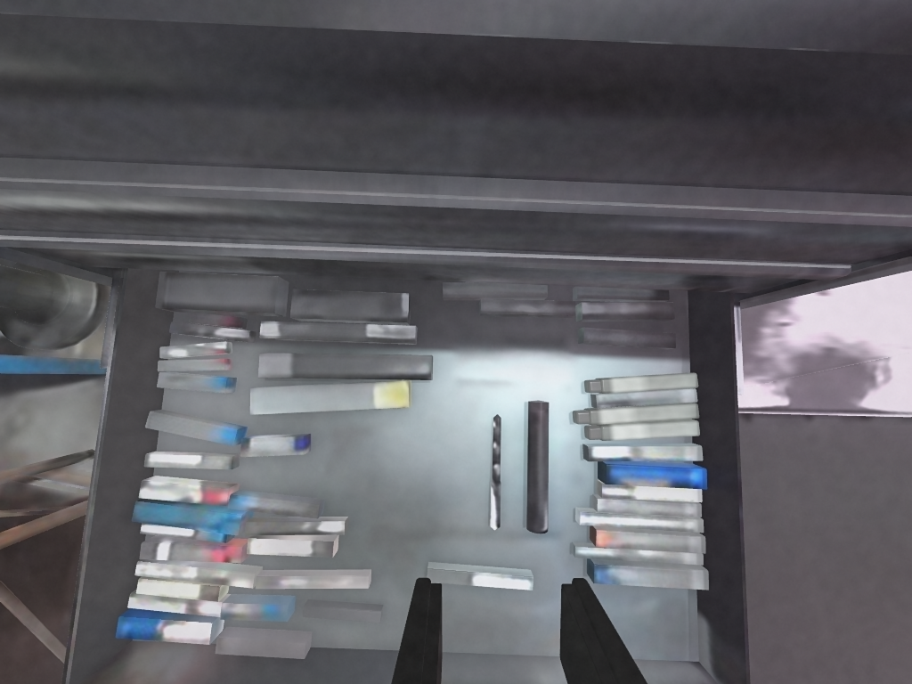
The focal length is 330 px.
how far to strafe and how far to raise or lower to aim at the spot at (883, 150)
5.3 inches right, then 5.6 inches up

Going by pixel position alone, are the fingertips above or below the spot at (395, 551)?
below

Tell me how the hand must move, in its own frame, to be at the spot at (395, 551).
2.9 inches left, then 5.9 inches down, then 9.1 inches forward

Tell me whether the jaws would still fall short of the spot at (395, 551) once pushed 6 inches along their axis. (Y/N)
Y

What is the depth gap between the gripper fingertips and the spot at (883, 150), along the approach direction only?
1.2 inches

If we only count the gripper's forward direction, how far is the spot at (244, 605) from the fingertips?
8.2 inches

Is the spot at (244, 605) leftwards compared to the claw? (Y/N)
Y

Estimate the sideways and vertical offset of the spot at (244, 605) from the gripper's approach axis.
8.3 inches left, then 7.3 inches down

